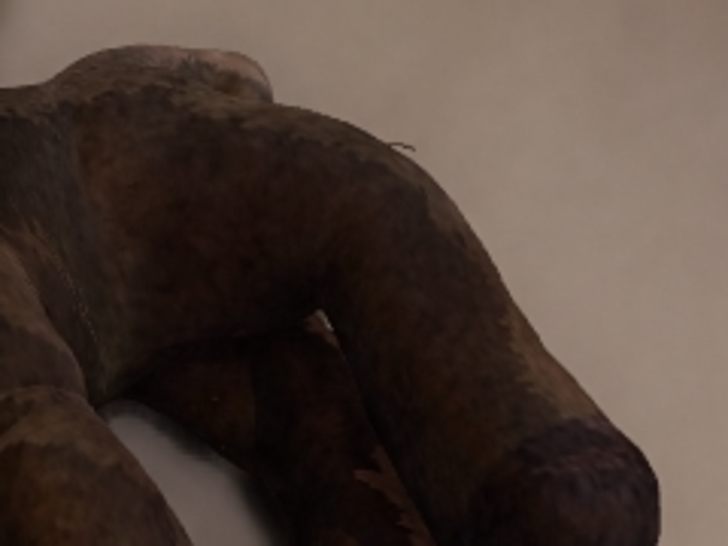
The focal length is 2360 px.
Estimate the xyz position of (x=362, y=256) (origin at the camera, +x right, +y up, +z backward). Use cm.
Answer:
(0.0, 0.2, -35.2)

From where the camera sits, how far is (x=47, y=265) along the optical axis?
343 millimetres

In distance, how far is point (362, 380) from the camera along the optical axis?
13.82 inches

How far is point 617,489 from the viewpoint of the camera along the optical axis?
33.2cm

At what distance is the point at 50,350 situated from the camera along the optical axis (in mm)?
319

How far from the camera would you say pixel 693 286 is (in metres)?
0.421

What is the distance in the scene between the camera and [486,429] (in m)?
0.336

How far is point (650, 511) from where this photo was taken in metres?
0.336

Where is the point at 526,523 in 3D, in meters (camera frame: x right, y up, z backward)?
(0.022, -0.035, -0.329)

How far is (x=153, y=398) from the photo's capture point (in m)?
0.383

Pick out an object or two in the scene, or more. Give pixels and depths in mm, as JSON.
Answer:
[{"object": "brown plush toy", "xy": [40, 320], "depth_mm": 324}]
